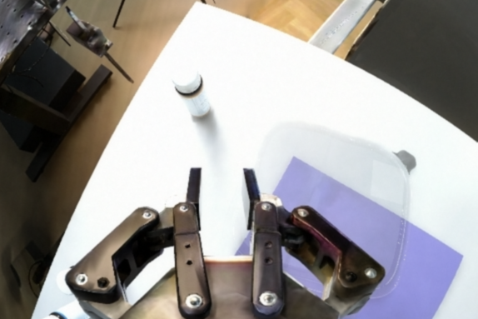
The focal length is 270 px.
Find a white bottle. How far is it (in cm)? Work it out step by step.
Position in the image: (201, 98)
Edges: (184, 103), (207, 93)
Size in the image = √((207 − 184)² + (103 − 93)²) = 25 px
True size ≈ 2.2 cm
Distance from the camera = focal length × true size ÷ size in the image = 270 × 2.2 ÷ 25 = 23.8 cm
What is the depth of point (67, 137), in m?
1.105
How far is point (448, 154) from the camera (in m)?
0.231
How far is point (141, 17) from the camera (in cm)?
121.0
